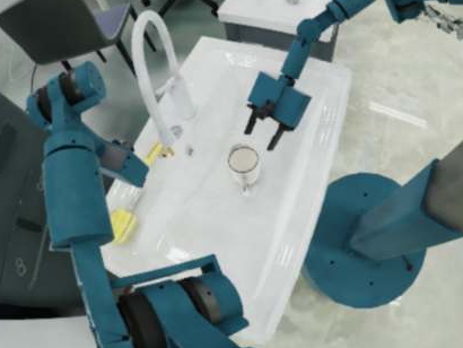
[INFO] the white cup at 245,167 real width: 77 mm
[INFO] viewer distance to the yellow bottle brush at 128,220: 574 mm
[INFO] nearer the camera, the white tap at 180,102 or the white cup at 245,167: The white tap
